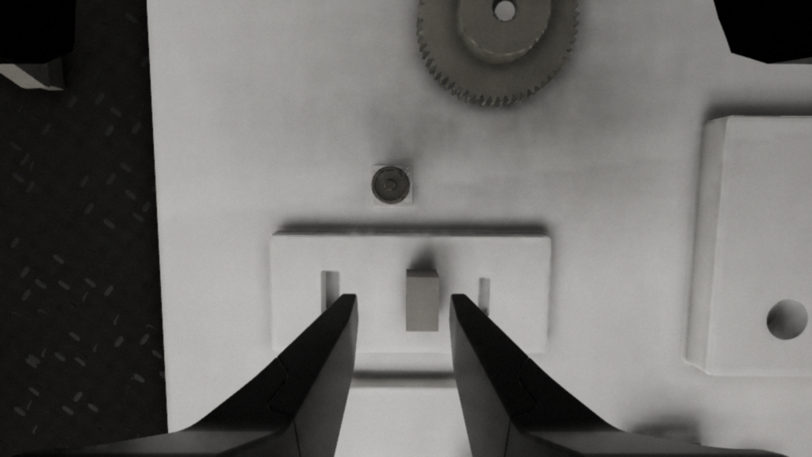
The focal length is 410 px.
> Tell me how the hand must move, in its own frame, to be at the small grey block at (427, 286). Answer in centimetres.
right: 0.9, down: 1.2, forward: 2.9
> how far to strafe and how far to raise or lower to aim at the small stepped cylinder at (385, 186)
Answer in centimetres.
left: 0.6, up: 2.6
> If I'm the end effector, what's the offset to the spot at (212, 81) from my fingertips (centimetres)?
left: 8.0, up: 5.5, forward: 8.0
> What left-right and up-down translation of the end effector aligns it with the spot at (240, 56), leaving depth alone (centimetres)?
left: 6.8, up: 6.5
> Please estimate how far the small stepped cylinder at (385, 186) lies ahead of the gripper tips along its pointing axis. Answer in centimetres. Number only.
3.3
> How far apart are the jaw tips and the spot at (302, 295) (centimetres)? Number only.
6.4
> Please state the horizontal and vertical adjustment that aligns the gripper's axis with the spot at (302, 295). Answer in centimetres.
left: 4.2, down: 2.5
